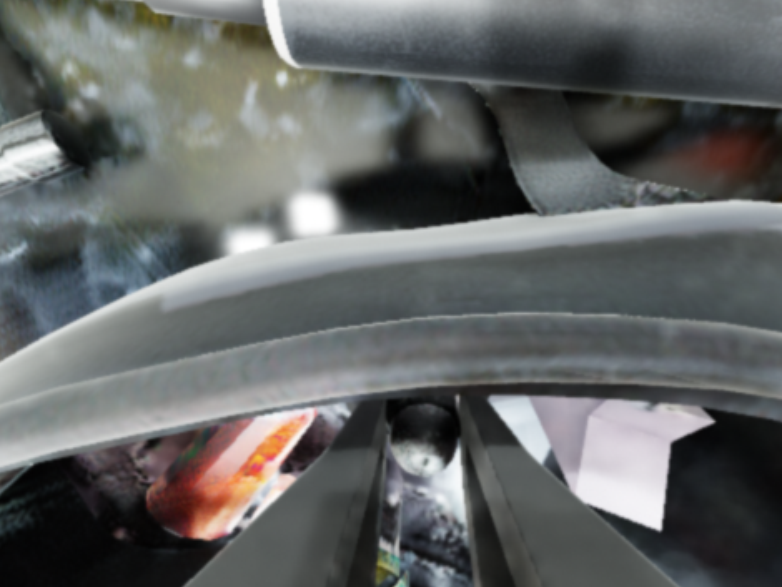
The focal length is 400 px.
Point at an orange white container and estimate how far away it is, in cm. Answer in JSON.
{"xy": [242, 473], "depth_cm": 12.7}
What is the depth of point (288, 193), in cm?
13.0
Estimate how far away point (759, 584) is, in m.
0.107
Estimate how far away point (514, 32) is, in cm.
7.9
